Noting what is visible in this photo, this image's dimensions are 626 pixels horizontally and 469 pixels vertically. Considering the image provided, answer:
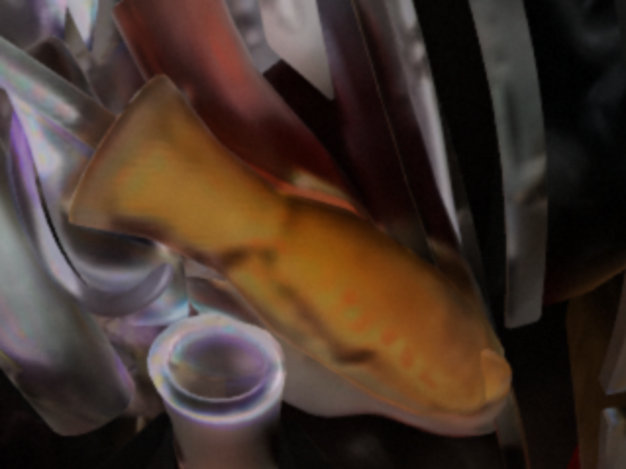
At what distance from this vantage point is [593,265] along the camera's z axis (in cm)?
11.1

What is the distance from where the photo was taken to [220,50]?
0.073m

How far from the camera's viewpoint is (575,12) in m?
0.087

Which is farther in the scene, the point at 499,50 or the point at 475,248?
the point at 475,248

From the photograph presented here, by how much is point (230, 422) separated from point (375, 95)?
0.068m

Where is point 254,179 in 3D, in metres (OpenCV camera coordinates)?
(-0.008, -0.008, 0.070)

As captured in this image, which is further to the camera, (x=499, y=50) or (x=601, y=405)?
(x=601, y=405)

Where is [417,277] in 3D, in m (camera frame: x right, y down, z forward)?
(0.017, 0.007, 0.080)

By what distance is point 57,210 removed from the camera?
0.239 ft

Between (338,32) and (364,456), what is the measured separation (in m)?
0.107

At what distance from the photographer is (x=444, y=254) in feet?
0.288

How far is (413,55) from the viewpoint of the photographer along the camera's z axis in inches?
3.08

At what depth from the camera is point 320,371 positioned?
0.095 metres

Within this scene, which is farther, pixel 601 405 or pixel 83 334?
pixel 601 405

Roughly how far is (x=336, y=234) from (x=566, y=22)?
6.6 centimetres

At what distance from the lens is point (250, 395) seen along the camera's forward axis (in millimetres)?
83

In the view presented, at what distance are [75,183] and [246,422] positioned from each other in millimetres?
54
